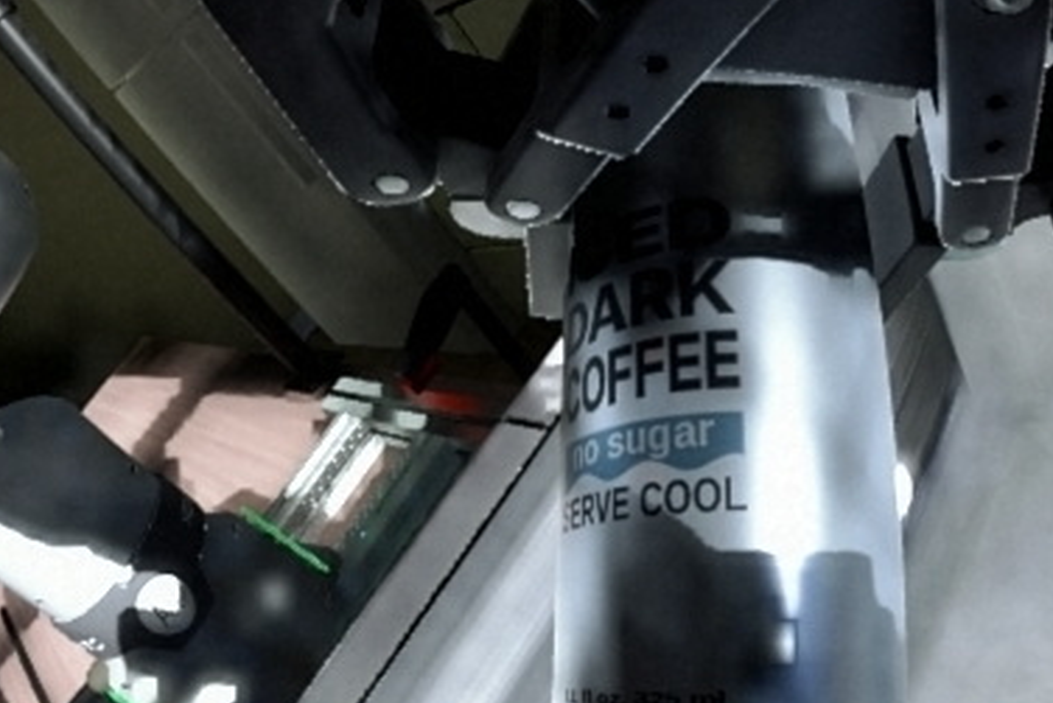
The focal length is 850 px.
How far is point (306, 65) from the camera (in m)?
0.089
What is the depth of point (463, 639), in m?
0.237
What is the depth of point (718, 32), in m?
0.077
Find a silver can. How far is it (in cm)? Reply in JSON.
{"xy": [751, 415], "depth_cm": 11.3}
